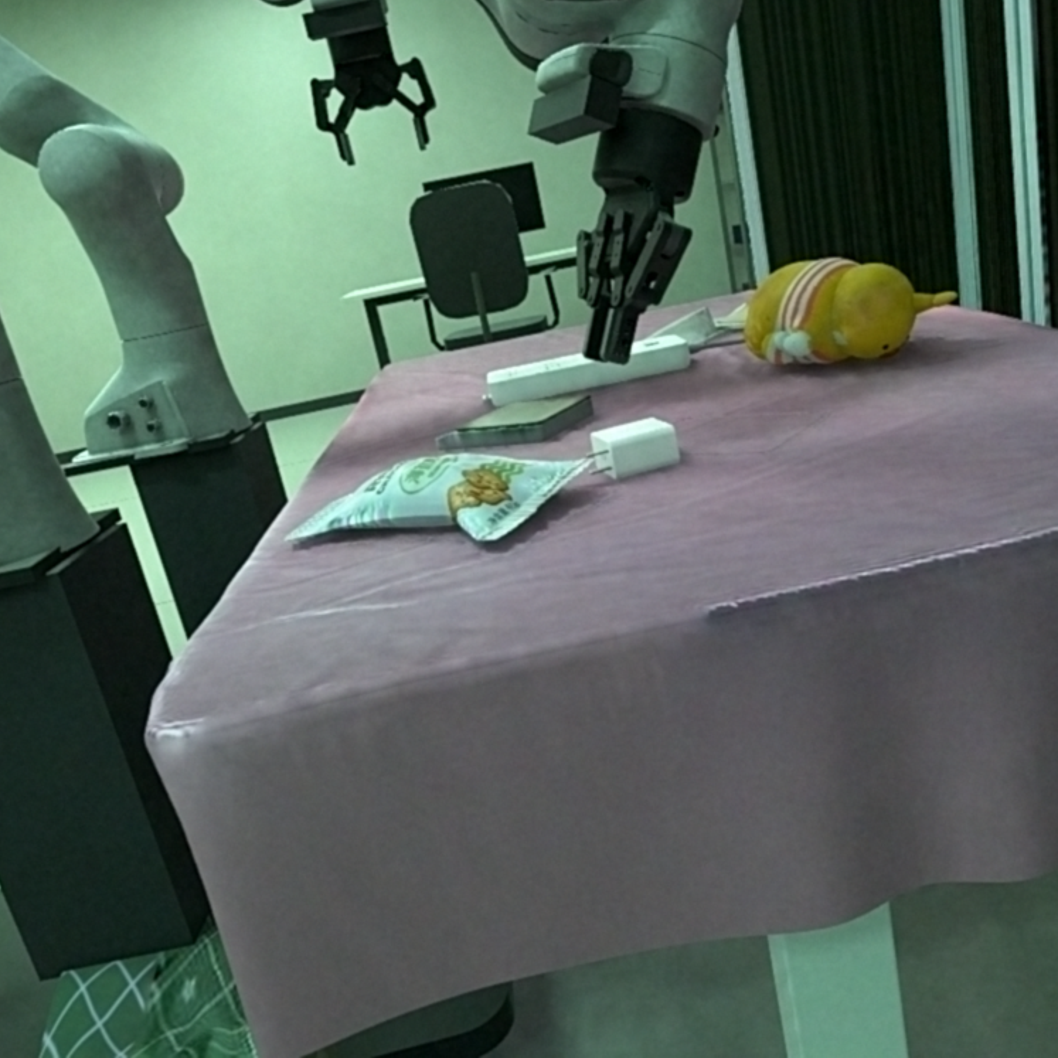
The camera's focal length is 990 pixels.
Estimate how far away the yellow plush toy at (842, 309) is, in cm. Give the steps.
Physical span ≈ 18.7 cm
Edges: (748, 314), (947, 304)
Apparent span = sqrt((947 - 748)^2 + (314 - 304)^2) = 199 px
Depth = focal length * physical span / apparent span = 990 * 18.7 / 199 = 93.0 cm
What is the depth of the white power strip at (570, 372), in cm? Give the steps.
Physical span ≈ 25.3 cm
Edges: (488, 390), (700, 346)
Apparent span = sqrt((700 - 488)^2 + (390 - 346)^2) = 217 px
Depth = focal length * physical span / apparent span = 990 * 25.3 / 217 = 115.4 cm
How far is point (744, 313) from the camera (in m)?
1.41
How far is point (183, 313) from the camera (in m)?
1.24
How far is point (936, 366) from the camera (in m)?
0.88
